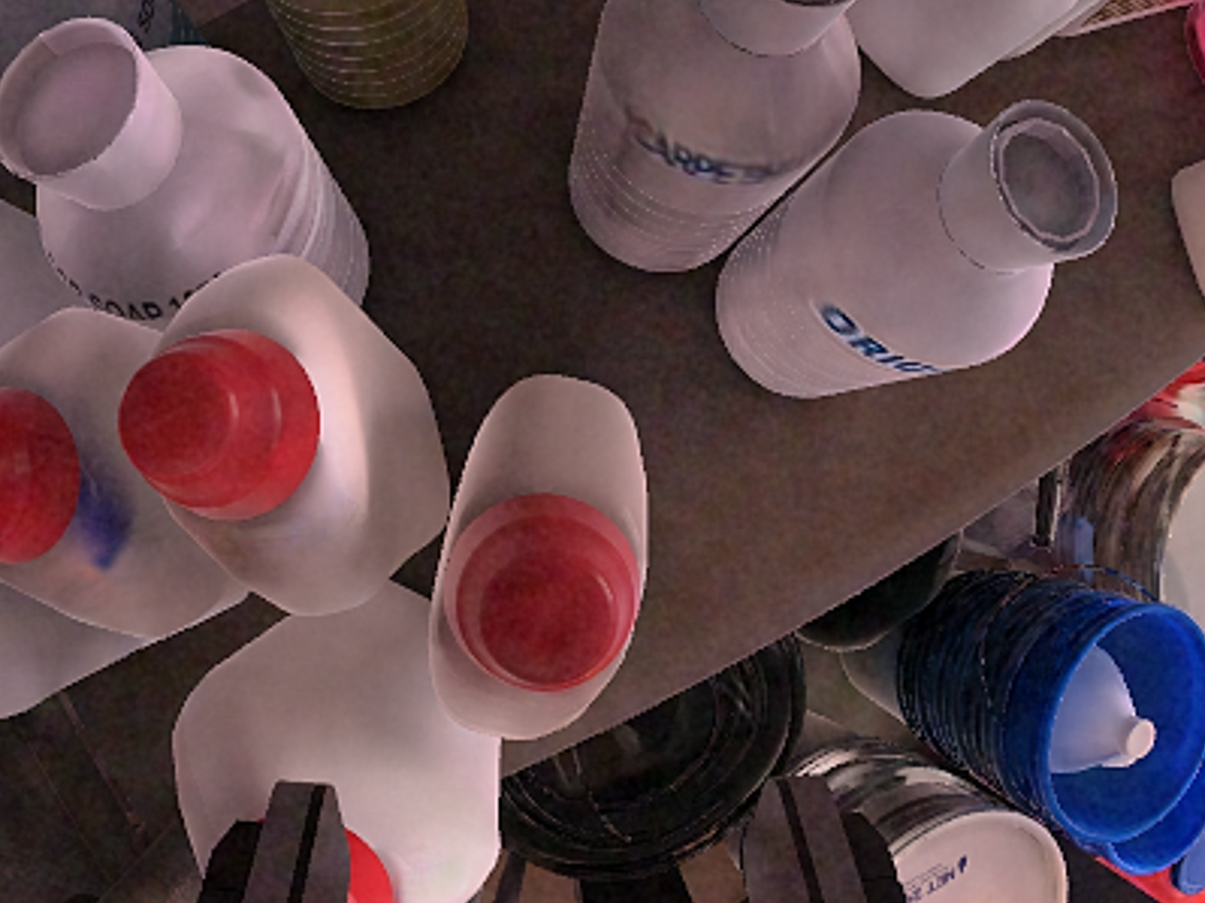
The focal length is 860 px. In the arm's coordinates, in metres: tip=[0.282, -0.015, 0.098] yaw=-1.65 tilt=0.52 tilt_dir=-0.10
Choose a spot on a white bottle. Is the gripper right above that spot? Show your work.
White bottle: pixel (590, 421)
Spot straight below the gripper: (536, 716)
Offset right in the picture ≈ 0.012 m
Offset up in the picture ≈ 0.057 m
Picture right, in the arm's axes = (cos(yaw), sin(yaw)) = (cos(-1.65), sin(-1.65)) = (-0.079, -0.997)
Picture up, in the arm's axes = (-sin(yaw), cos(yaw)) = (0.997, -0.079)
Move = offset right · picture right + offset up · picture up = 0.012 · (-0.079, -0.997) + 0.057 · (0.997, -0.079) = (0.056, -0.016) m
Goal = tip + move = (0.282, -0.015) + (0.056, -0.016) = (0.338, -0.031) m
Length of the move = √(0.056² + (-0.016)²) = 0.058 m
Lined up (within 0.02 m)? 0.058 ≥ 0.02, so no
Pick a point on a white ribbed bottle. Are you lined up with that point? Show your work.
White ribbed bottle: pixel (665, 203)
Spot straight below the gripper: (536, 716)
Offset right in the picture ≈ 0.050 m
Offset up in the picture ≈ 0.138 m
Picture right, in the arm's axes = (cos(yaw), sin(yaw)) = (cos(-1.65), sin(-1.65)) = (-0.079, -0.997)
Picture up, in the arm's axes = (-sin(yaw), cos(yaw)) = (0.997, -0.079)
Move = offset right · picture right + offset up · picture up = 0.050 · (-0.079, -0.997) + 0.138 · (0.997, -0.079) = (0.134, -0.061) m
Goal = tip + move = (0.282, -0.015) + (0.134, -0.061) = (0.416, -0.076) m
Length of the move = √(0.134² + (-0.061)²) = 0.147 m
Lined up (within 0.02 m)? 0.147 ≥ 0.02, so no
